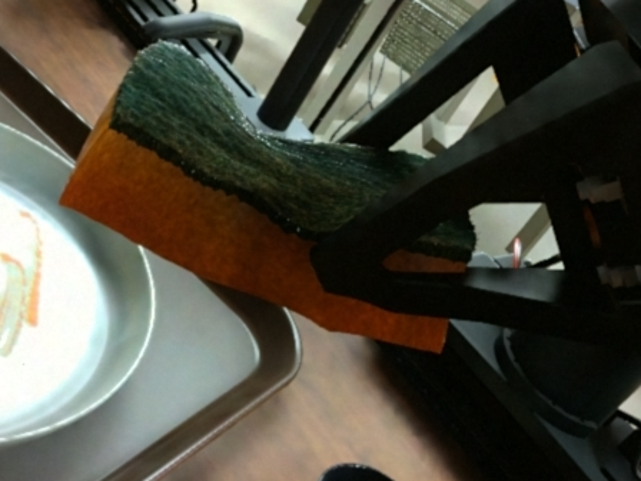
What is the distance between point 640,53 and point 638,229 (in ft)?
0.18

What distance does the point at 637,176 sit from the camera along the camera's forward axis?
0.536ft

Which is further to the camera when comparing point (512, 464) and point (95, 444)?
point (512, 464)

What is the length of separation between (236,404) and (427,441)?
12.0 cm

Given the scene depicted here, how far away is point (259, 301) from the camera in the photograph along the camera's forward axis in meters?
0.44

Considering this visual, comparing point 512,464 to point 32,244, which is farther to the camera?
point 512,464

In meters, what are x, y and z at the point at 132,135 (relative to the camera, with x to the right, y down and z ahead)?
(-0.040, -0.022, 0.183)

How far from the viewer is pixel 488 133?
0.17 meters

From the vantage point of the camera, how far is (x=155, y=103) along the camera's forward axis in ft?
0.63

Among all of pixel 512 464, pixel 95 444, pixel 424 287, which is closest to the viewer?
pixel 424 287

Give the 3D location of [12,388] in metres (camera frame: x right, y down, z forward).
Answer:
(-0.117, 0.056, 0.326)

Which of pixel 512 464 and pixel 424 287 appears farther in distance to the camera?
pixel 512 464

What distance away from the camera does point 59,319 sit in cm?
36.3

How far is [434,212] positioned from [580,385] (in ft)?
0.86

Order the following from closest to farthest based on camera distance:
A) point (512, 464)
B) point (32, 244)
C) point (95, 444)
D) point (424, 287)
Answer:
point (424, 287), point (95, 444), point (32, 244), point (512, 464)

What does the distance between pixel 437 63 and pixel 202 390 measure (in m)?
0.21

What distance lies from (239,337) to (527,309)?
250 mm

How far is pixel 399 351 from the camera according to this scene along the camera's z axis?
48.6 centimetres

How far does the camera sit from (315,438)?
1.325ft

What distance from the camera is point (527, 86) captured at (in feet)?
0.74

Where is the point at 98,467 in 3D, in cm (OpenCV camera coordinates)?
(-8.4, 8.5, 32.5)

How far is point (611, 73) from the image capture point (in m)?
0.16

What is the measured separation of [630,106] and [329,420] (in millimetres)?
289
